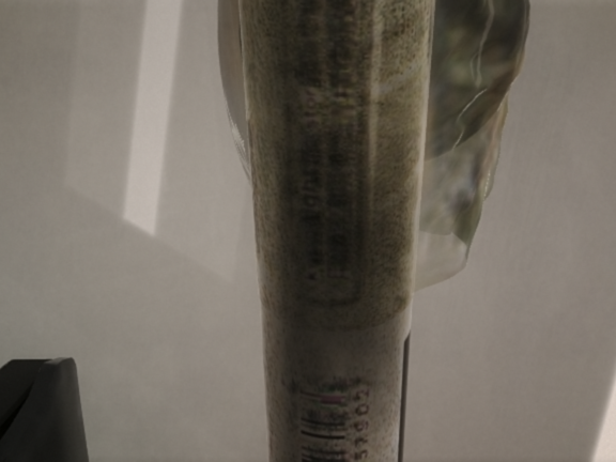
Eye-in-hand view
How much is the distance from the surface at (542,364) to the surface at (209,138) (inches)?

3.4 inches

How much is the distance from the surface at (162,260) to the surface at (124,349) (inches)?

0.7 inches

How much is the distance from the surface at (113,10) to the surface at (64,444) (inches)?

3.8 inches

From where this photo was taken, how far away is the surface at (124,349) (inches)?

7.1 inches

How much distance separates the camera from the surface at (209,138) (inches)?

6.7 inches

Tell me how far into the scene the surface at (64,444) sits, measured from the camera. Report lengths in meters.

0.083 meters

